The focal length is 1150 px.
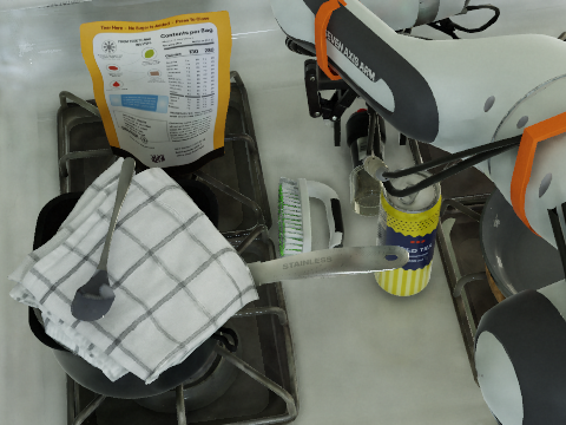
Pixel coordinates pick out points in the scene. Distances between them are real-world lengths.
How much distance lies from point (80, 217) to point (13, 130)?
0.335 metres

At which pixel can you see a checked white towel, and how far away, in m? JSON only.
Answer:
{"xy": [159, 294], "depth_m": 0.960}

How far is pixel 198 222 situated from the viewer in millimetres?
1008

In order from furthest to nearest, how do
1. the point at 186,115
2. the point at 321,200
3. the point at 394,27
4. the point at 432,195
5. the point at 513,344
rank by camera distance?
1. the point at 321,200
2. the point at 186,115
3. the point at 432,195
4. the point at 394,27
5. the point at 513,344

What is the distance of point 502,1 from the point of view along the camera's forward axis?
1.387m

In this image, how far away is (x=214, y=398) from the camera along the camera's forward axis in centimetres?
112.4

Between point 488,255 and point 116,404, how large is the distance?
1.275 ft

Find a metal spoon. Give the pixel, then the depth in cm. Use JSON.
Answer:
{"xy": [103, 295], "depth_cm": 95.8}

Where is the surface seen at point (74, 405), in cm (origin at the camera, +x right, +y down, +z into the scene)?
(-20.0, 18.5, 110.0)

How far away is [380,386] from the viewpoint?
1106 millimetres

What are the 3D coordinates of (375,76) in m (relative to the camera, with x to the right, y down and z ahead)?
(0.069, -0.102, 0.862)

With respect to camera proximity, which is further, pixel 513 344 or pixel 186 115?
pixel 186 115

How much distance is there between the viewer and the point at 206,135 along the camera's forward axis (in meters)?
1.196

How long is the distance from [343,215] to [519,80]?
1.520 ft

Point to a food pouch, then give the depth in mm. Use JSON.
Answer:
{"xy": [160, 79], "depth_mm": 1140}

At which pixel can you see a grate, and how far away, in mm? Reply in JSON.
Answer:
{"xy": [283, 321], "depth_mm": 1137}

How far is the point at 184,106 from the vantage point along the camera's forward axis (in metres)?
1.158

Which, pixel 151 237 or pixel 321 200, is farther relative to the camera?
pixel 321 200

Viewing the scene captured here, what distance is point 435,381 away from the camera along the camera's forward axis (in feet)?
3.636

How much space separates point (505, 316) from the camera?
73.8 cm

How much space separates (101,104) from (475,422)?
48.4 cm

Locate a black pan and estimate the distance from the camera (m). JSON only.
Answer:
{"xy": [270, 269], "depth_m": 1.026}
